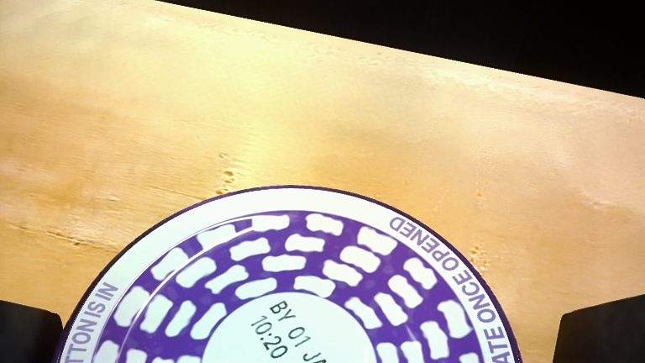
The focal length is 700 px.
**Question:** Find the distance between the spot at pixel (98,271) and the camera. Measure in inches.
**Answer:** It's 10.3 inches away.

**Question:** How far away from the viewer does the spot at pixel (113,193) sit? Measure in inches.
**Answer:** Maybe 11.2 inches.

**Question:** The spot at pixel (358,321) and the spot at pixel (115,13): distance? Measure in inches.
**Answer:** roughly 11.9 inches

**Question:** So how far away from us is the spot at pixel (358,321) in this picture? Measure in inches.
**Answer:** 4.0 inches.

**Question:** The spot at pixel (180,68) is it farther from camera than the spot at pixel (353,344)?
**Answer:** yes

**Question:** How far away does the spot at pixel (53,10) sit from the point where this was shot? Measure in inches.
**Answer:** About 14.2 inches.

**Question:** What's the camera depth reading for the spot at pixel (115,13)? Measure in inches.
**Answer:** I'd say 14.2 inches.

